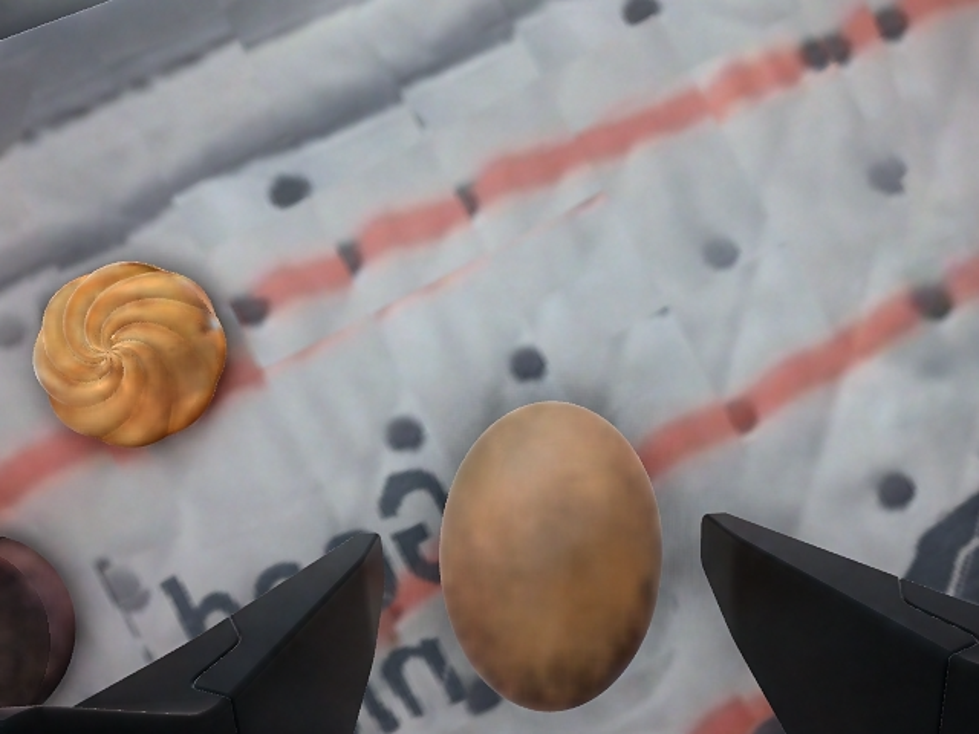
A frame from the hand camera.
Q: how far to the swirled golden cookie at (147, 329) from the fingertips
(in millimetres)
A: 98
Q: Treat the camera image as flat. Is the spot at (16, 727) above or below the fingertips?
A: Below
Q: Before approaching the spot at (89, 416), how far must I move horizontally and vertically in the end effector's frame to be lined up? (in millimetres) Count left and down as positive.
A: (99, -18)
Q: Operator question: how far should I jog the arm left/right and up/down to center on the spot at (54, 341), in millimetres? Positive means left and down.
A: (107, -34)
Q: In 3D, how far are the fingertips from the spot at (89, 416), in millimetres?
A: 104
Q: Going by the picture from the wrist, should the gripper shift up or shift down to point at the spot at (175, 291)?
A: up
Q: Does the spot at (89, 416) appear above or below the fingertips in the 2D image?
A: Above
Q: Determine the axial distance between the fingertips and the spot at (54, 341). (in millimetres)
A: 32
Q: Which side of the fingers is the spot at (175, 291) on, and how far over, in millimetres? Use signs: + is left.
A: 81
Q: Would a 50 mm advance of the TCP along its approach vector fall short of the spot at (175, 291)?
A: No
